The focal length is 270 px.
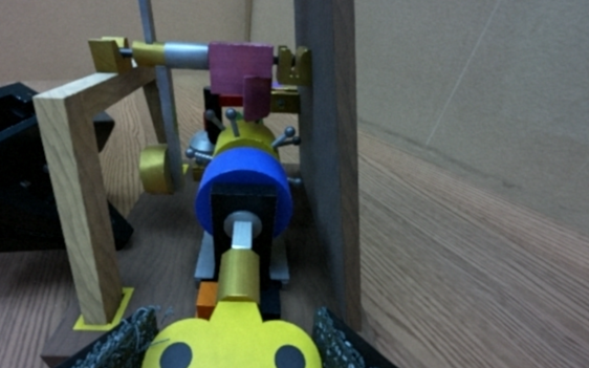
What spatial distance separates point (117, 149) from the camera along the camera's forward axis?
1.122 ft

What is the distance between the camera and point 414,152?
0.44 m

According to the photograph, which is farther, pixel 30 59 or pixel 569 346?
pixel 30 59

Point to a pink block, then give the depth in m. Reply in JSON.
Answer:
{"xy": [237, 73], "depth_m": 0.149}

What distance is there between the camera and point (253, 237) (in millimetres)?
127

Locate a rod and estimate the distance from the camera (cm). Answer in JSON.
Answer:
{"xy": [147, 50], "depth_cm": 13.7}

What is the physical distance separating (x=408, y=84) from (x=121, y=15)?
27.90 inches

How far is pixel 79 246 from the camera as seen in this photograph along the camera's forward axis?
11.0 centimetres

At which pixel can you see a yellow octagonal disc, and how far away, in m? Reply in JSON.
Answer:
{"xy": [152, 168], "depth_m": 0.163}

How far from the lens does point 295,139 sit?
0.640ft

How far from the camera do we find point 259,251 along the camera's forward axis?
0.442 feet

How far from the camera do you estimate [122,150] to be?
34.1 centimetres

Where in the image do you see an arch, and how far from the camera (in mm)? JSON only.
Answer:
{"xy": [111, 79], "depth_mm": 129}

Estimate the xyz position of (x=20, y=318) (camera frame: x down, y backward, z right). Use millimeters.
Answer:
(84, -140, -173)

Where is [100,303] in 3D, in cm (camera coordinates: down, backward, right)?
(6.1, -12.0, -10.0)

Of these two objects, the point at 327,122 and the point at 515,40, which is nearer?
the point at 327,122

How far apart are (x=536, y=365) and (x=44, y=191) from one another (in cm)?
31.7

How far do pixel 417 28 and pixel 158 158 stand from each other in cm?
40.1

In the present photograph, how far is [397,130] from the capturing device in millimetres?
458

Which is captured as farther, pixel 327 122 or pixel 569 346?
pixel 569 346

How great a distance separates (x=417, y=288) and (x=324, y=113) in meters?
0.16
